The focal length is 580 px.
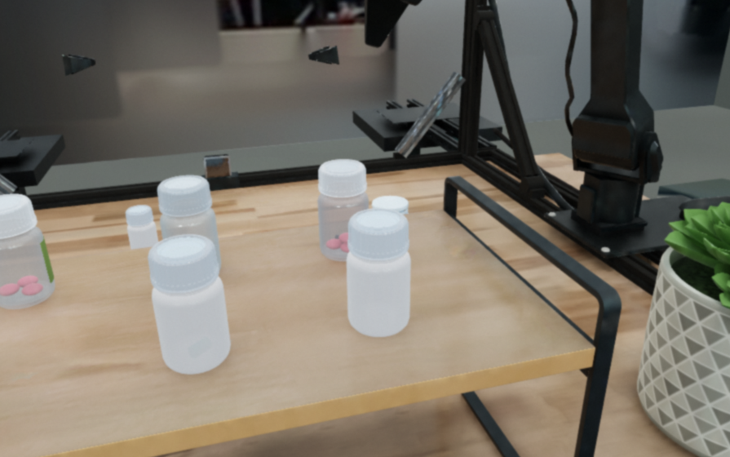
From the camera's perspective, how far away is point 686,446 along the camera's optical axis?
42.9 centimetres

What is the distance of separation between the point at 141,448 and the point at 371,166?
791 mm

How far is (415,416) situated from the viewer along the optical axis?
46.6 centimetres

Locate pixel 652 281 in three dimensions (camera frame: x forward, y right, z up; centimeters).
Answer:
(62.5, 30.2, -5.5)

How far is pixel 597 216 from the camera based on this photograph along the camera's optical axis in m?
0.708

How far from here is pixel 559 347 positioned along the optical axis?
0.990 ft

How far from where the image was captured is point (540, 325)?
320 mm

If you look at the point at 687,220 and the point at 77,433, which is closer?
the point at 77,433

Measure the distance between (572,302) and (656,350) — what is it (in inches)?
7.13

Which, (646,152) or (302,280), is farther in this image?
(646,152)

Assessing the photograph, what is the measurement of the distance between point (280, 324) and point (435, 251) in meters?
0.130

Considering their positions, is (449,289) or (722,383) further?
(722,383)

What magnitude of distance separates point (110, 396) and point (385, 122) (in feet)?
3.689

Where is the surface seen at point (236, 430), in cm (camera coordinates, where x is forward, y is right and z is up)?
(25.9, -5.7, -9.0)

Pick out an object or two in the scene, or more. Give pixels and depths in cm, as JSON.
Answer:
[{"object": "small white medicine bottle", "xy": [179, 321], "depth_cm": 26.8}]

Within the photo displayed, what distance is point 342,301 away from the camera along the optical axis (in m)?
0.344

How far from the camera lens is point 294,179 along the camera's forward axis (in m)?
0.972

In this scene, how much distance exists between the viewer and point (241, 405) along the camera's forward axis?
10.37 inches
